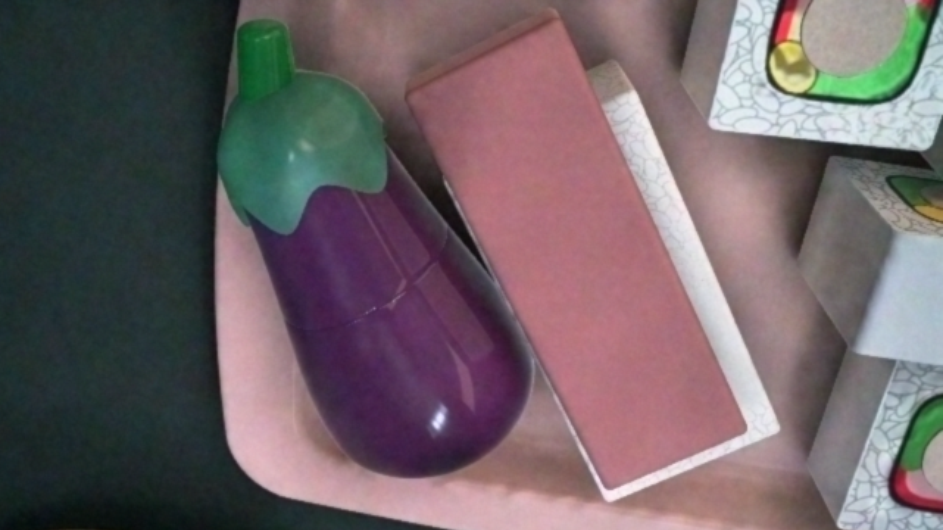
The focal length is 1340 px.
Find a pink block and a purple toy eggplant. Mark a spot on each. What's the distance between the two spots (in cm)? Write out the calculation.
Pink block: at (506, 149), depth ~ 20.2 cm
Purple toy eggplant: at (362, 276), depth ~ 20.7 cm
Offset in the image plane ~ 2.9 cm
Depth offset = 20.7 - 20.2 = 0.5 cm
Straight-line distance = sqrt(offset in the image plane**2 + depth offset**2) = sqrt(2.9**2 + 0.5**2) = 2.9 cm
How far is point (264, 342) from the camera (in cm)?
24.2
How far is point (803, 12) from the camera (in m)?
0.20
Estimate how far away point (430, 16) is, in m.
0.23
